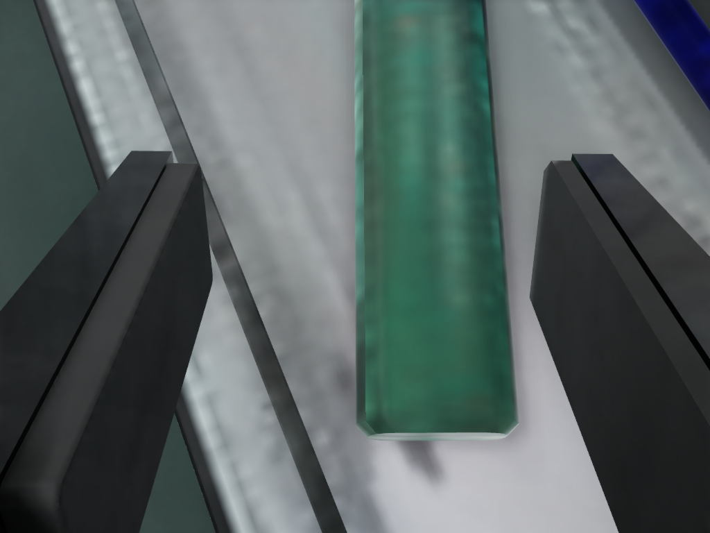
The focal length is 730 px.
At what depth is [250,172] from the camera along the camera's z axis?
4.43 inches

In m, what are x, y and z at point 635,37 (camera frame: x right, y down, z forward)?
(0.047, -0.038, 0.121)

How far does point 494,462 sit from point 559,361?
34mm

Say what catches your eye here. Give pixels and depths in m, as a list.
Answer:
- green rectangular block [409, 259]: 0.096 m

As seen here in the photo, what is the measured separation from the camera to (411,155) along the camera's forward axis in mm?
102

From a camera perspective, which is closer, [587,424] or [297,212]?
[587,424]

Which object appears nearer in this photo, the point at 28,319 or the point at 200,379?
the point at 28,319

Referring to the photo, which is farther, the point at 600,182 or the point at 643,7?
the point at 643,7

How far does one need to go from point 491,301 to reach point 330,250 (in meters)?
0.03

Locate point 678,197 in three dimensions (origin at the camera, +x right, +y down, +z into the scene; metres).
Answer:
(0.049, -0.011, 0.111)

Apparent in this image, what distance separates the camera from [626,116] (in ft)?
0.38

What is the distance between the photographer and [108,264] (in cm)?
5.4

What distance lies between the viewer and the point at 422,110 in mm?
104

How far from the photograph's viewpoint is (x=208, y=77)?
0.388 ft

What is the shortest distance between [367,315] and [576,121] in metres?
0.05

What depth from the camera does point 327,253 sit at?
108mm

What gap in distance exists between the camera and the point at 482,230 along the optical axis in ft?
0.32

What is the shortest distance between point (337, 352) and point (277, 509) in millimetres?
22
